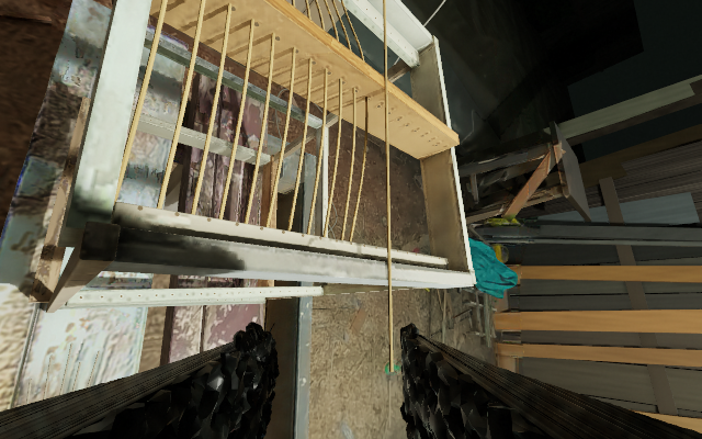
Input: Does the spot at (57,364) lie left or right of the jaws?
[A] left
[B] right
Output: [A]
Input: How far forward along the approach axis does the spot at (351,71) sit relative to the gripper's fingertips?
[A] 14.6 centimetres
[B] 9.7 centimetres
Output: [B]
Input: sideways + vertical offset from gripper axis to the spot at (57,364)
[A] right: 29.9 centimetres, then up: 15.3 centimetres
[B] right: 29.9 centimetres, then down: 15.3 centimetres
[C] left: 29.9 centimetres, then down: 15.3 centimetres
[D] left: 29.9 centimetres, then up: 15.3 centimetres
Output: [C]
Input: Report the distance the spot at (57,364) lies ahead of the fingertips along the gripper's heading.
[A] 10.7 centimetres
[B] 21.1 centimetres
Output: [B]
